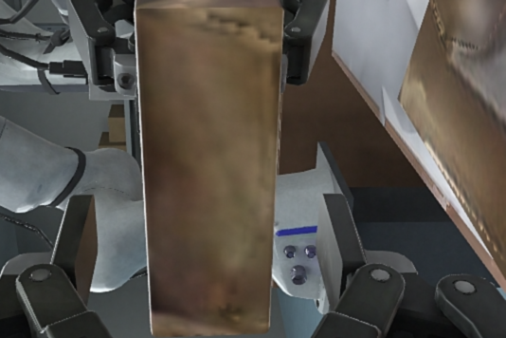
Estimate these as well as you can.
Tell me how much farther the gripper must advance to line up with the parcel near (183, 68). (Unit: centimetres) Leave out the unit.
Answer:
1.6
What lateral offset separates pixel (314, 17) from the gripper's fingertips (centimetres)? Leave out the unit. Positive means right.
Answer:
+5.2
Suppose you drive the end effector forward by 5.9 centimeters. Would you still come up short of pixel (314, 17)? Answer yes or no.
Answer:
Yes.
What's the offset between my fingertips and pixel (172, 32), per axis of my own frame (centimetres)? Leave out the unit. Positive means right and up and forward.
Answer:
(-1.0, +5.2, +1.6)
How far is the parcel near (183, 68) from the tool's pointing line, up or down, in the wrist camera image (centimetres)? Leave out the unit. Count up as positive.
Answer:
+4.1
Which horizontal and vertical shift centers the end effector on pixel (166, 328) (centimetres)? Leave out the unit. Use signs: + is right and up.
Answer:
(-1.5, -5.8)
In the gripper's camera frame: up or down to point at pixel (314, 17)?
Answer:
up
